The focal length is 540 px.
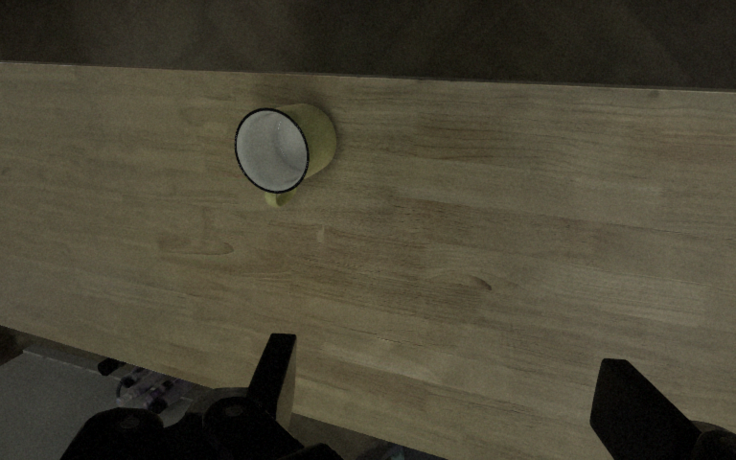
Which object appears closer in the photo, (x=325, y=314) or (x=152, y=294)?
(x=325, y=314)

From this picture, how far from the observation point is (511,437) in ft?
2.33

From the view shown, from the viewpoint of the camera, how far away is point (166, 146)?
2.537 ft

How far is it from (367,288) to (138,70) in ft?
1.42

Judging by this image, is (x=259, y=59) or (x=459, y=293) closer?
(x=459, y=293)

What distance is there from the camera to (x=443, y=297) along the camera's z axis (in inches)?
26.73

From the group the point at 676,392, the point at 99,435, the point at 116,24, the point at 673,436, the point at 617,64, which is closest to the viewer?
the point at 99,435

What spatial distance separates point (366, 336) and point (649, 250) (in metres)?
0.37

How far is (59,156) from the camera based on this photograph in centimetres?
86.7

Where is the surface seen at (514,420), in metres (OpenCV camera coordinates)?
(0.187, 0.244, 0.698)

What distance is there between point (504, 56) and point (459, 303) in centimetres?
74.2

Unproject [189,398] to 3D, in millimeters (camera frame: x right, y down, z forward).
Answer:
(-643, 605, 1960)

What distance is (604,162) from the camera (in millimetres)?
554

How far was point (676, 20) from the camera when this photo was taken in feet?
3.49

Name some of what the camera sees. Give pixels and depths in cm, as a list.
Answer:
- yellow mug (260,142): 65.4 cm

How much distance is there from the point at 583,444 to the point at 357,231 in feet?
1.25

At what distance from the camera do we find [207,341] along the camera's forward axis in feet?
2.87

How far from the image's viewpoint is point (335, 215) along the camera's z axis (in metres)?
0.70
